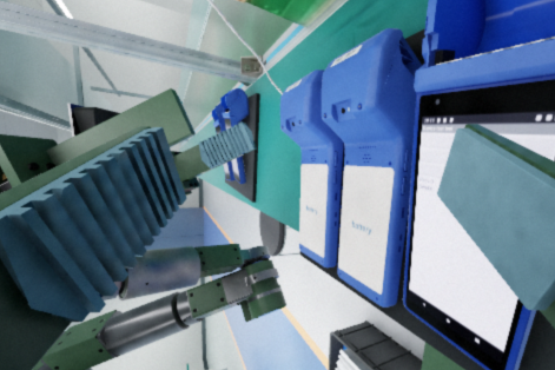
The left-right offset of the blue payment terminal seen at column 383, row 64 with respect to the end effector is 0.051 m right.
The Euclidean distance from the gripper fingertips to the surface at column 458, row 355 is 0.192 m.
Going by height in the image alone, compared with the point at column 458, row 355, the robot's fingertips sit higher.
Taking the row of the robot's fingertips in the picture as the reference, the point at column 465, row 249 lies below it.
